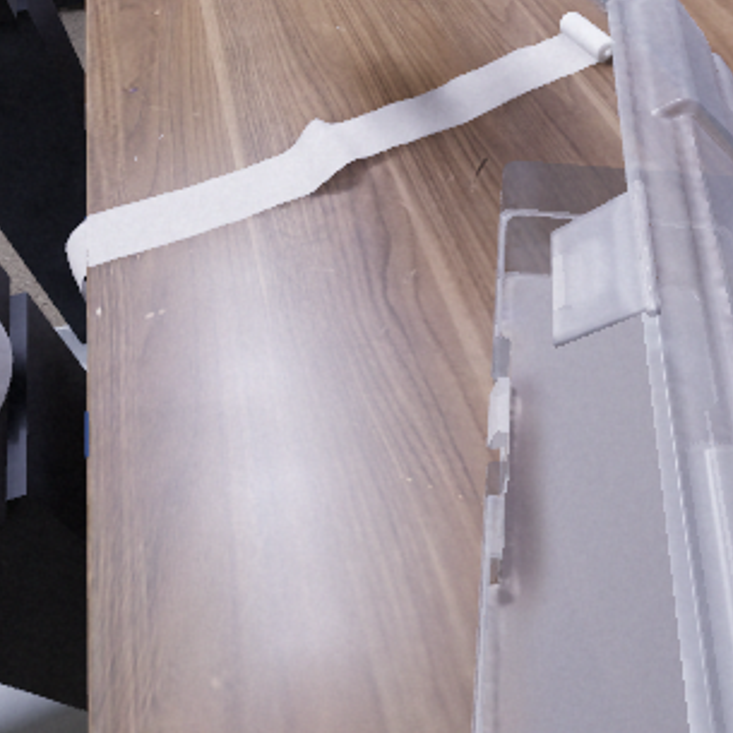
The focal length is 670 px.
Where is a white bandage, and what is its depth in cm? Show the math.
Location: (335, 140)
Opposite edges: (70, 265), (593, 25)
Size in the image = sqrt((593 - 70)^2 + (265 - 25)^2) = 575 px
Real size: about 45.1 cm
Depth = focal length * real size / size in the image = 670 * 45.1 / 575 = 52.6 cm
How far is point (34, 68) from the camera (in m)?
0.674
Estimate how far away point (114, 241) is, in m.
0.442
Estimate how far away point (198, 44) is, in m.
0.589
